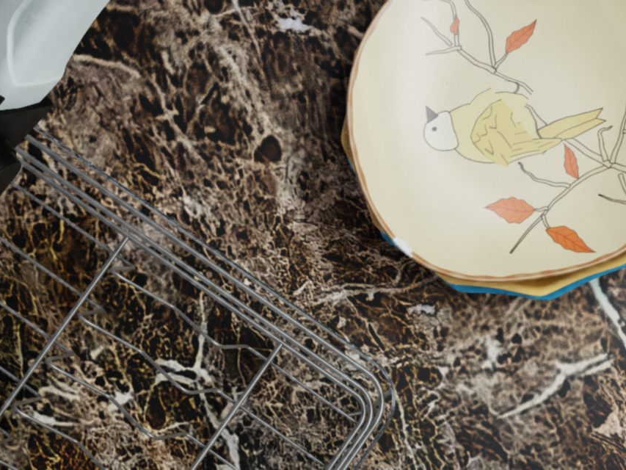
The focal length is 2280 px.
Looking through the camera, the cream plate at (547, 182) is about 4 ft away.
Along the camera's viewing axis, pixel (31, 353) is 4 ft out.
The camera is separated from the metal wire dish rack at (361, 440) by 4 ft.
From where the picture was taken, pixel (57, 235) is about 4 ft away.
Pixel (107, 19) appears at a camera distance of 4 ft.
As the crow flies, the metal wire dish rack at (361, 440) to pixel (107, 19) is 1 ft.
